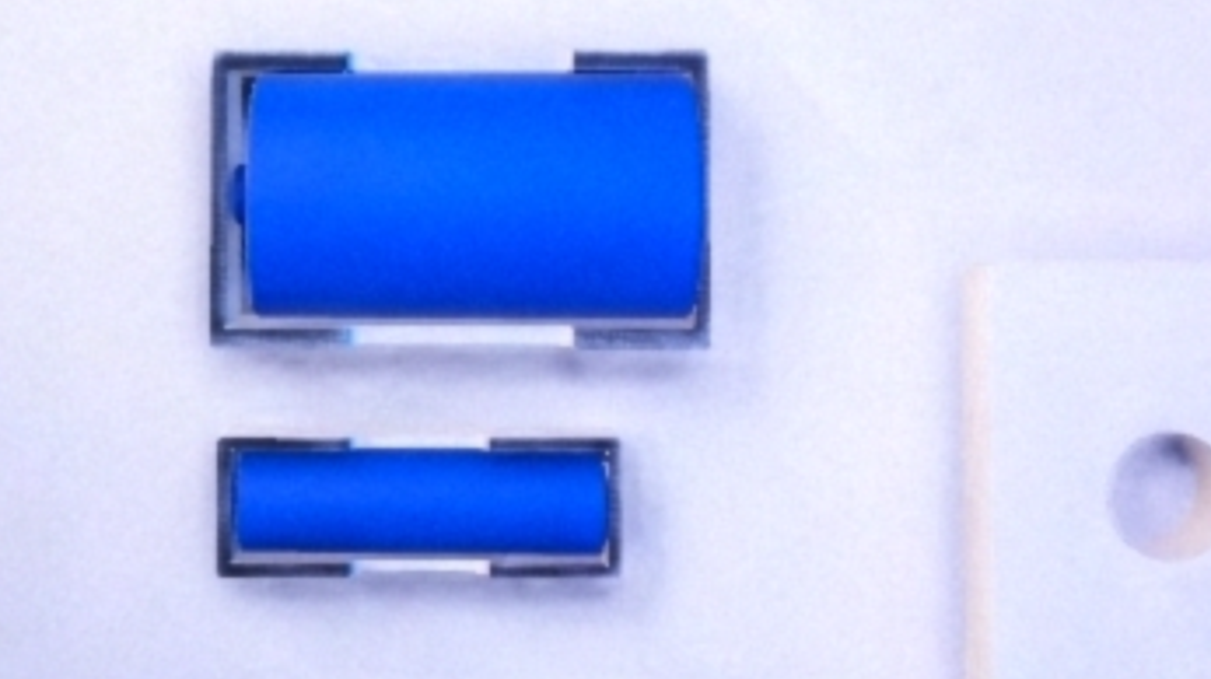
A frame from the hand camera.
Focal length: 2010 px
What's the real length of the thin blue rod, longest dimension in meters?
0.050
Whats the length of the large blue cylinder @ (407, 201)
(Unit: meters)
0.060
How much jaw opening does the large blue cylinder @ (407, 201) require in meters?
0.032
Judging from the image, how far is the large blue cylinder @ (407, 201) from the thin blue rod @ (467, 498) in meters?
0.045
